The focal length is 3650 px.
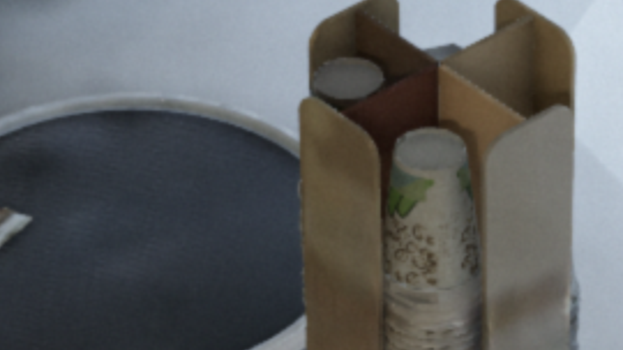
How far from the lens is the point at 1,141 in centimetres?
362.8

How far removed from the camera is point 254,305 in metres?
3.42

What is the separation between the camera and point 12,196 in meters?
3.56

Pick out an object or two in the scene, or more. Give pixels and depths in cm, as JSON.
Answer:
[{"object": "round tray", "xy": [137, 298], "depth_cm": 343.1}, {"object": "cup", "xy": [428, 171], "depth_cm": 290.0}]

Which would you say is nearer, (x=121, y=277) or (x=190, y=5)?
(x=121, y=277)

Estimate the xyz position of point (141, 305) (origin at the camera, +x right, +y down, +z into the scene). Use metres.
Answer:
(-0.159, 0.122, 3.423)

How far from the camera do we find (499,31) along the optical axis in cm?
300.2

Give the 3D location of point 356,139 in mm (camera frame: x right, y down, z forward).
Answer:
(36, -28, 2902)

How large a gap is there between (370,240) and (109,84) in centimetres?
84.4

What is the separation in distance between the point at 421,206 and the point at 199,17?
3.135 feet

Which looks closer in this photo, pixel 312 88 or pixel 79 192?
pixel 312 88

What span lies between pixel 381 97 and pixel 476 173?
0.365ft

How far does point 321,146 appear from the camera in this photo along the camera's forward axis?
294.9cm

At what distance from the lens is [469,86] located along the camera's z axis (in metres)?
2.94

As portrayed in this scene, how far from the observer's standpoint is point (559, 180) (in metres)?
2.96

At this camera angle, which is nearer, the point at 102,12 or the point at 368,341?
the point at 368,341

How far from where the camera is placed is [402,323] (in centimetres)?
298.9

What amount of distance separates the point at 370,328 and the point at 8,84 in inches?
33.42
